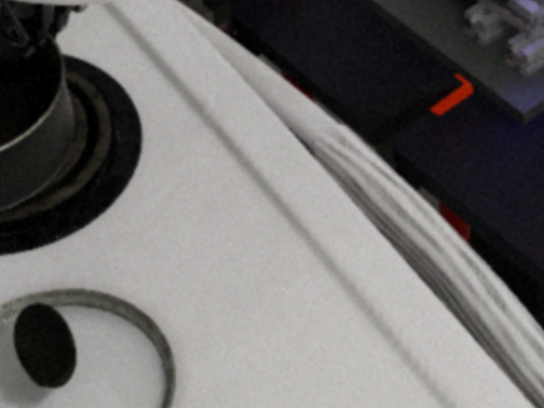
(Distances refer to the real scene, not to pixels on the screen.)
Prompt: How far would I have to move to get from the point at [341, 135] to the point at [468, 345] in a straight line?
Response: About 0.24 m.

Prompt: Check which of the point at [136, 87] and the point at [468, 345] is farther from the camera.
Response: The point at [136, 87].

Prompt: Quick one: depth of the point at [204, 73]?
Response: About 1.28 m.

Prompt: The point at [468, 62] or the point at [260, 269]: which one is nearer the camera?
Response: The point at [260, 269].

